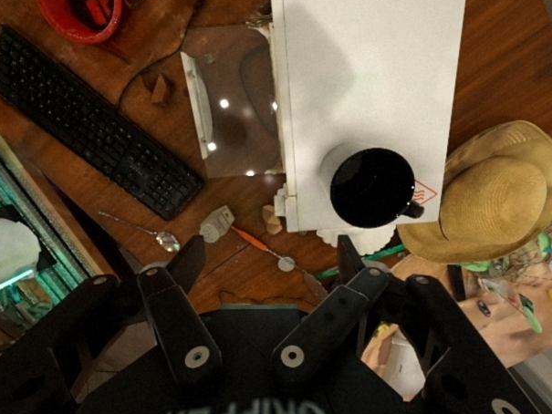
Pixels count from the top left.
Planning a pinch grasp on the black cup at 372,174: how wide is it, in cm? Roughly is fine. Answer: 8
Is the black keyboard at 152,168 or the black cup at 372,174 the nearer one? Answer: black cup
Quick one: depth of the red bowl, in cm? Roughly is fine. Answer: 44
Checking: how far is the straw hat from my camera right now, in cm? Roughly is fine. Answer: 39
